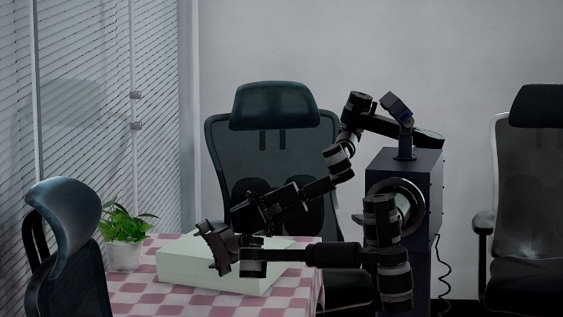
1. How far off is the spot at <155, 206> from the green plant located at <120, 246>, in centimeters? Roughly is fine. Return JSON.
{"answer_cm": 110}
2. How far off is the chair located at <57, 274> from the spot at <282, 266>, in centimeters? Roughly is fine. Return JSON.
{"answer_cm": 98}
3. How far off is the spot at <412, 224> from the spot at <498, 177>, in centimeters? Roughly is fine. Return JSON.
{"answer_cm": 160}
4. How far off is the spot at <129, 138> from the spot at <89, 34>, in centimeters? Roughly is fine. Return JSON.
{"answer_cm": 65}
